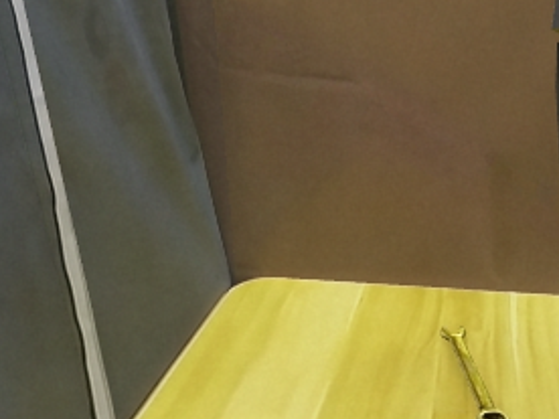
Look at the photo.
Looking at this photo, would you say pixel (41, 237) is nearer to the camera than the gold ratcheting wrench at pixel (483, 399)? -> Yes
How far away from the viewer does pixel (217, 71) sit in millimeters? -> 765 mm
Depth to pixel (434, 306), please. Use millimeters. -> 723 mm
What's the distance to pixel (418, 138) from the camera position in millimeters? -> 739 mm
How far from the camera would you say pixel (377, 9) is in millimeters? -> 712 mm
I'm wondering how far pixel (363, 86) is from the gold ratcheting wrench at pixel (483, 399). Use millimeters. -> 324 mm
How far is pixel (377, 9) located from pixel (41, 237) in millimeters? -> 397 mm
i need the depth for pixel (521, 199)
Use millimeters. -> 732 mm
